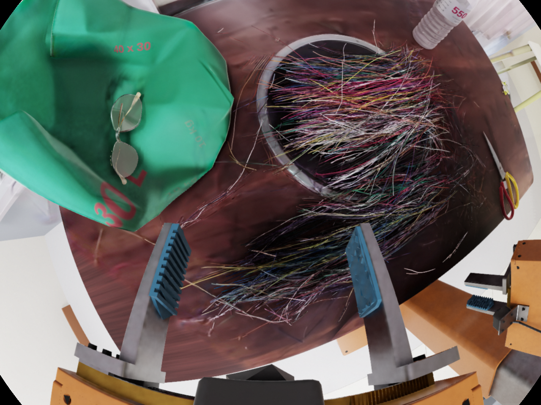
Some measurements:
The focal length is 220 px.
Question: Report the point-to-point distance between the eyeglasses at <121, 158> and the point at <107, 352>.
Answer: 25.9 centimeters.

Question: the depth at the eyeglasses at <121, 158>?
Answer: 24.1 centimeters.

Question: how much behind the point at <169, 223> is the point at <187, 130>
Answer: 16.4 centimeters.

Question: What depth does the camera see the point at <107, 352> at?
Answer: 5.1 centimeters.

